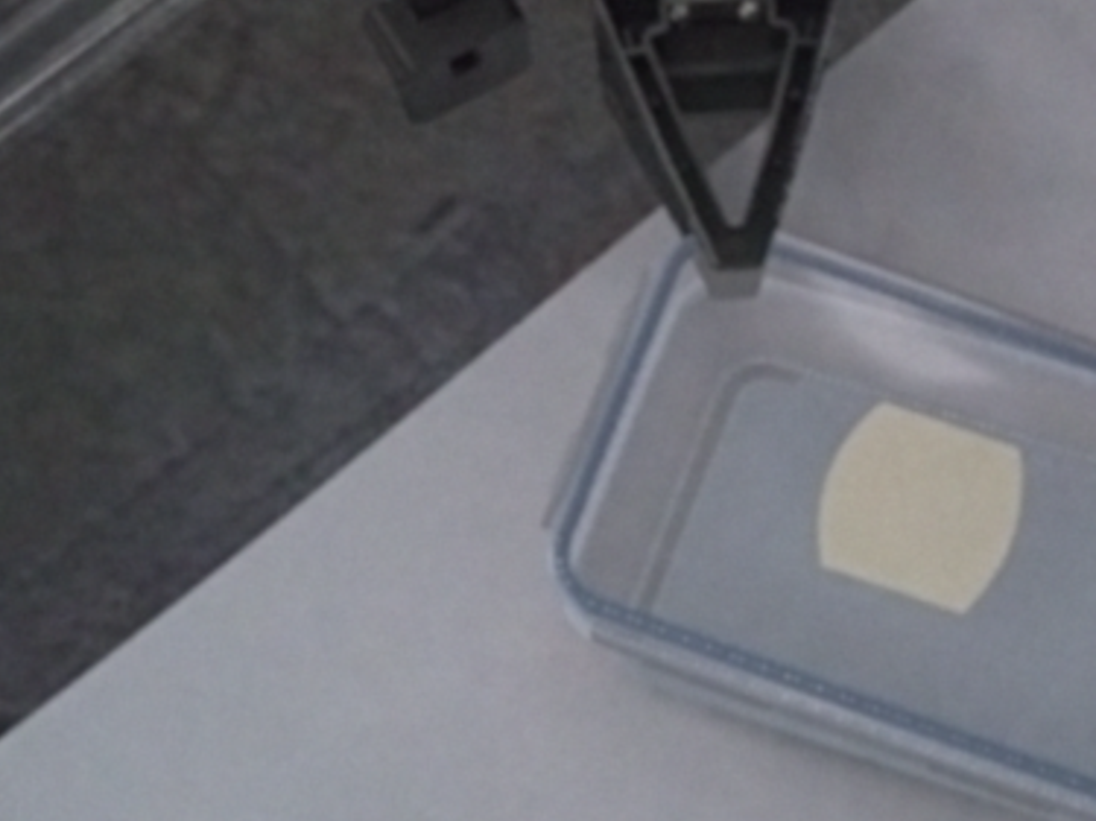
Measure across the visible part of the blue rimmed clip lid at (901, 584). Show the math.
True size: about 13.2 cm
Edges: (846, 738), (1003, 307)
Size in the image = sqrt((1003 - 846)^2 + (738 - 307)^2) = 459 px
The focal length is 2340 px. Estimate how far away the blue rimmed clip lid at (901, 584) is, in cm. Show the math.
Depth = focal length * true size / size in the image = 2340 * 13.2 / 459 = 67.3 cm
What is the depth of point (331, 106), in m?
1.527
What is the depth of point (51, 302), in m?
1.511
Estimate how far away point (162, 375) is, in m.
1.488
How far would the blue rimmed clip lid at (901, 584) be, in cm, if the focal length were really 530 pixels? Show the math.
Depth = focal length * true size / size in the image = 530 * 13.2 / 459 = 15.2 cm
